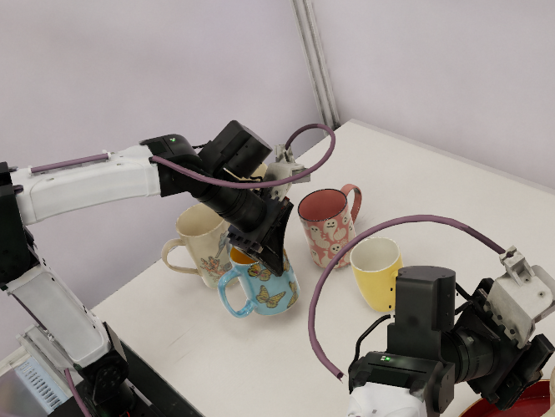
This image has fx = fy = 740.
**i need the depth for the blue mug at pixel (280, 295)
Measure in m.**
Around 1.18 m

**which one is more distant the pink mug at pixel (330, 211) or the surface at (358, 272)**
The pink mug at pixel (330, 211)

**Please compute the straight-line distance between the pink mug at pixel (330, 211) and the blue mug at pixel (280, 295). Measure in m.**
Around 0.23 m

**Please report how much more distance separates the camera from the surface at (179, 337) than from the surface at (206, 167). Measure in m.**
Around 0.27 m

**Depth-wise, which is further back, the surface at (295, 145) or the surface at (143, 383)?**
The surface at (295, 145)

